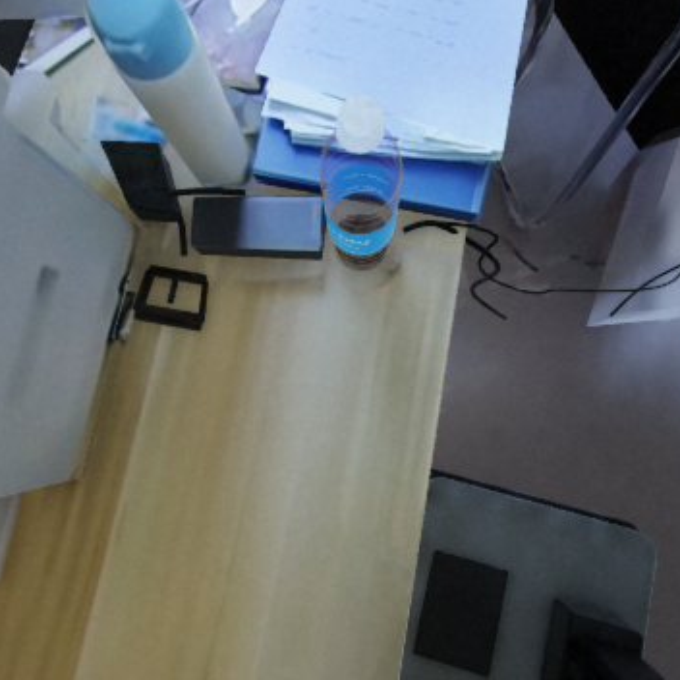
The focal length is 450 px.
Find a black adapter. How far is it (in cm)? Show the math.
Position in the image: (132, 172)
Edge pixels: (129, 141), (165, 222)
Size in pixels = √((165 − 129)² + (222 − 141)²) = 89 px
Physical size ≈ 9.3 cm
Distance from the camera = focal length × physical size / size in pixels = 450 × 9.3 / 89 = 47.0 cm
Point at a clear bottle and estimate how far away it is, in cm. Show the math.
Position in the image: (364, 217)
Edge pixels: (322, 199), (399, 199)
Size in pixels = 399 − 322 = 77 px
Physical size ≈ 5.7 cm
Distance from the camera = focal length × physical size / size in pixels = 450 × 5.7 / 77 = 33.3 cm
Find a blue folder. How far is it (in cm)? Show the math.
Position in the image: (443, 196)
Edge pixels: (442, 216), (447, 162)
Size in pixels = √((447 − 442)² + (216 − 162)²) = 54 px
Physical size ≈ 5.4 cm
Distance from the camera = focal length × physical size / size in pixels = 450 × 5.4 / 54 = 45.0 cm
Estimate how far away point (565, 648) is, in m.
0.806
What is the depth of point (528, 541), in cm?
91.0
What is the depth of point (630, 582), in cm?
88.5
